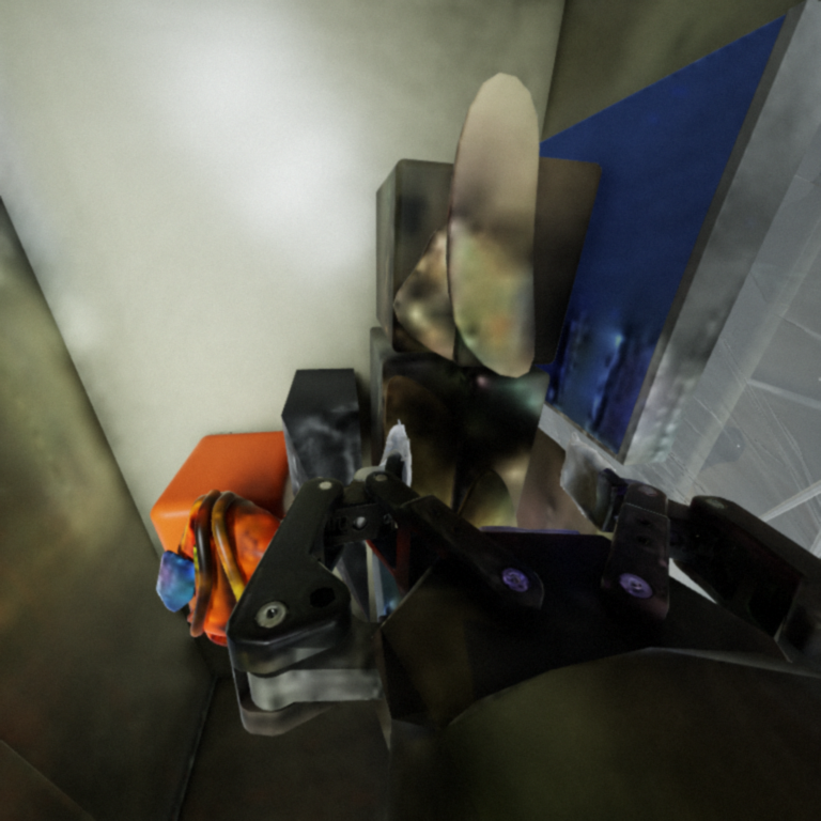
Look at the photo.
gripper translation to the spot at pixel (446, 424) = 0.7 inches to the left, then 0.3 inches up, then 0.3 inches forward
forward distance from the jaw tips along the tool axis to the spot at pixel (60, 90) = 1.6 inches
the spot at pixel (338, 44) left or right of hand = left
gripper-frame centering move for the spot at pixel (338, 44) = 3.1 inches to the left, then 8.1 inches up
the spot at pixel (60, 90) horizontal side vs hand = left
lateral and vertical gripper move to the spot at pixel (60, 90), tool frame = 8.5 inches to the left, then 6.9 inches up
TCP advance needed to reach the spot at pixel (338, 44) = 2.7 inches
